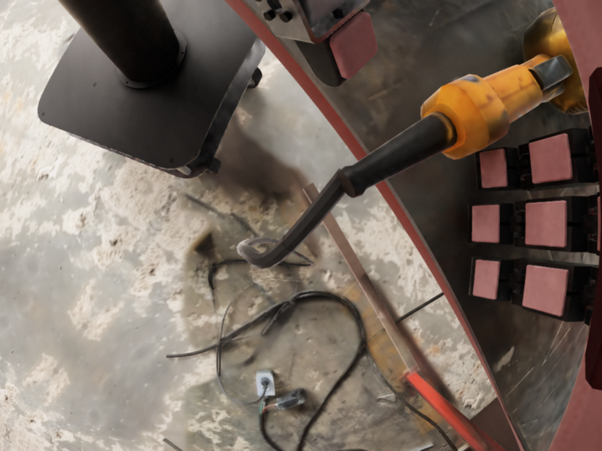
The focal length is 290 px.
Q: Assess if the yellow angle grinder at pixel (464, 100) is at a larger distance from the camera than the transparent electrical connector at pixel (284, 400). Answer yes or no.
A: No.
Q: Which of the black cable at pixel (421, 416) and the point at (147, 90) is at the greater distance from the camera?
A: The black cable at pixel (421, 416).
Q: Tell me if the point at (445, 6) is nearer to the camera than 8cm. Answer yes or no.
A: No.
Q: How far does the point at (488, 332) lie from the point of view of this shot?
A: 0.193m.
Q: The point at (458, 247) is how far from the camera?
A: 0.189m.
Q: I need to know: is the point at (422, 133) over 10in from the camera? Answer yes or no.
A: No.
